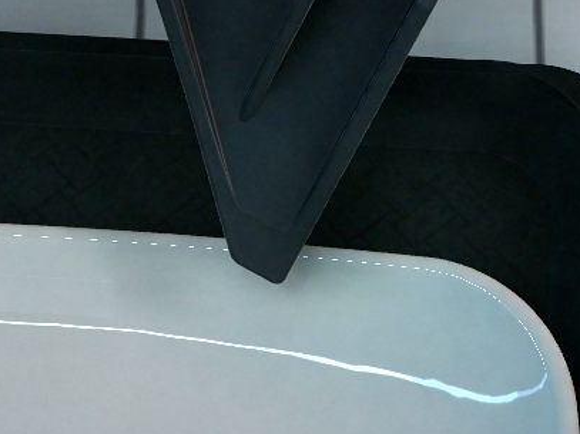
Estimate how far from the lens the surface at (x=104, y=7) is. Measure in cm. Digits only.
Answer:
66.4
Camera distance of the surface at (x=388, y=232) (cm)? Digits only.
Answer:
63.2
How far back from the lens is the surface at (x=480, y=40) (cm)? Digits only.
Answer:
65.9
Find the distance between the surface at (x=215, y=248) and the camera. Measure in cm. Digits only.
Answer:
60.6
